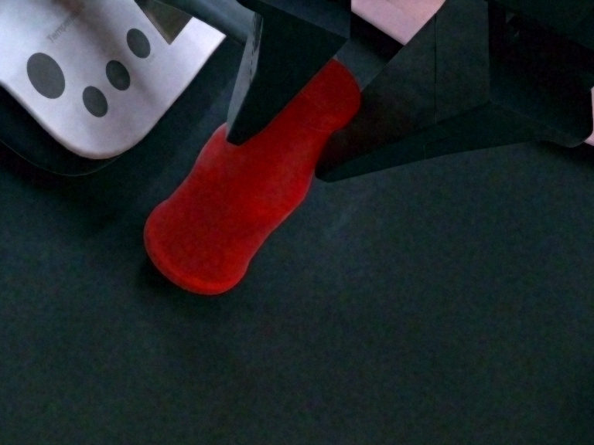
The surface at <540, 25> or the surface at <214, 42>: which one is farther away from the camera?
the surface at <214, 42>

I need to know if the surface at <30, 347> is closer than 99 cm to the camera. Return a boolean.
true

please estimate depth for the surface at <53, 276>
56.7 cm

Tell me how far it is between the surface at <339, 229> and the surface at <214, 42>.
6.6 cm

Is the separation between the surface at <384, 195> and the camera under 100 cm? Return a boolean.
true

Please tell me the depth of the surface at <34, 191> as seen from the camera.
58.2 cm

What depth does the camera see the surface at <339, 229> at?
63.4 cm

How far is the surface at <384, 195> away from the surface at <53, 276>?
12.7 cm

